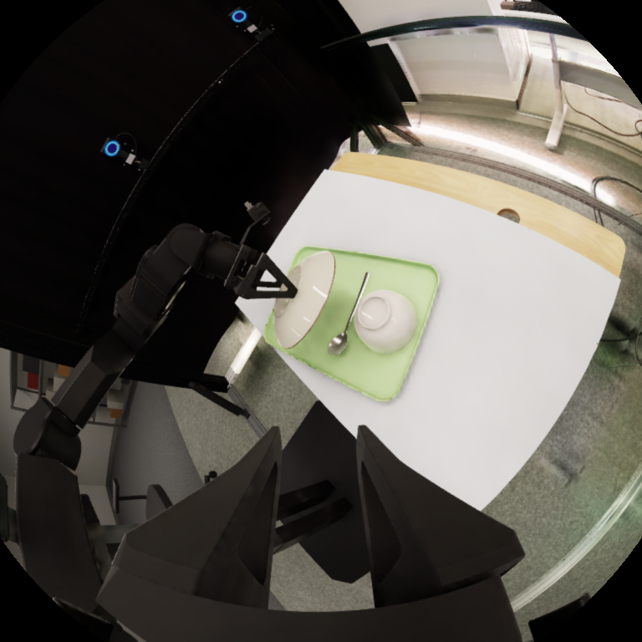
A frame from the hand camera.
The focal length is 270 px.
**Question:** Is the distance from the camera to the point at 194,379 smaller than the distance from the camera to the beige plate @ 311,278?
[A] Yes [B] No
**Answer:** B

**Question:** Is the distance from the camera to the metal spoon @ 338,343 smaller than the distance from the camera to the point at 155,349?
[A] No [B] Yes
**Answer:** B

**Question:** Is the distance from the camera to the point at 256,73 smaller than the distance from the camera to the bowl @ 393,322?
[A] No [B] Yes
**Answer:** A

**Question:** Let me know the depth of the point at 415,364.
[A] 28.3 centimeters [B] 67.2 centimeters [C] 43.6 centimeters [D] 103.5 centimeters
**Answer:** C

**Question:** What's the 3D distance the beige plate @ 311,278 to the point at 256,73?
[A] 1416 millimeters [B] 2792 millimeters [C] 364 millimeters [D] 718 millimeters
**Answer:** A

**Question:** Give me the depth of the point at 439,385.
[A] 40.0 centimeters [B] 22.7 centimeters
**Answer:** A

